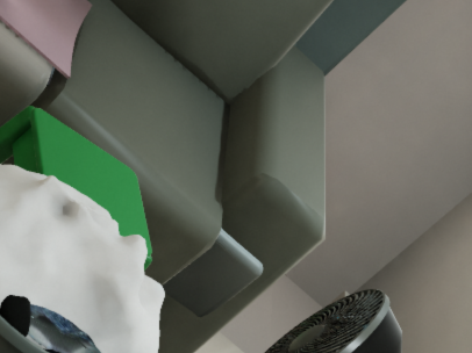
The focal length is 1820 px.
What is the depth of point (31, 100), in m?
3.467
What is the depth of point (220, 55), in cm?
400.7
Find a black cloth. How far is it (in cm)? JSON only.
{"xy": [9, 307], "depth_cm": 239.2}
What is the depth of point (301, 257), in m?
3.705
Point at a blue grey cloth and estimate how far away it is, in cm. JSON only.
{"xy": [52, 332], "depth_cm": 243.6}
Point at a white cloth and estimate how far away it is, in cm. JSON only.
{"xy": [52, 223], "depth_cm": 246.7}
